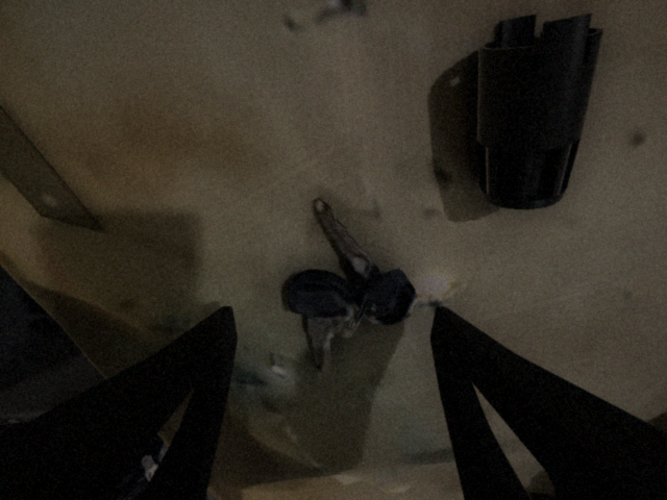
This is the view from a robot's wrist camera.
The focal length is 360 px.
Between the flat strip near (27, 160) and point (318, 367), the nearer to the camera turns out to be the flat strip near (27, 160).
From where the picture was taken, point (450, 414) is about 10.0 cm away.
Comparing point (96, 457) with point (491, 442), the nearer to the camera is point (96, 457).
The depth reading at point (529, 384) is 6.7 cm.
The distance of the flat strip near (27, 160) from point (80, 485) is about 10.2 cm.
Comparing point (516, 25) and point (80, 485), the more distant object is point (516, 25).
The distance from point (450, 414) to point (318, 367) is 5.6 cm.
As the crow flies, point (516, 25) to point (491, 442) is 10.5 cm.
